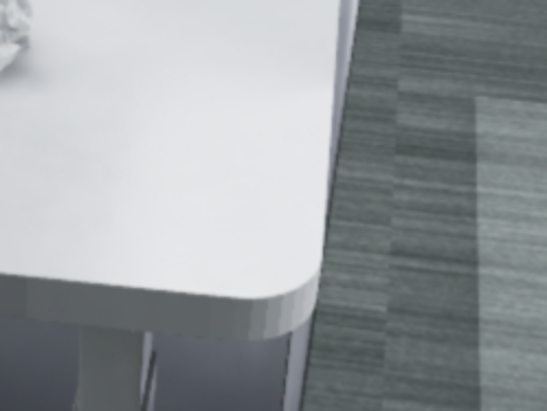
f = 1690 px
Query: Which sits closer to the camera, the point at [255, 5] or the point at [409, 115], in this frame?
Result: the point at [255, 5]
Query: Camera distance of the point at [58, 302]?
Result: about 72.4 cm
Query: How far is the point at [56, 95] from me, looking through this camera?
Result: about 83.2 cm
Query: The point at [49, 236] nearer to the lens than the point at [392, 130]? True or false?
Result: true
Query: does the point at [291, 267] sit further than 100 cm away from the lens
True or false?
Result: false
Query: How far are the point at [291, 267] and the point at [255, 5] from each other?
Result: about 22.6 cm
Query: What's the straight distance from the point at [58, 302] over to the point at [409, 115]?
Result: about 153.2 cm
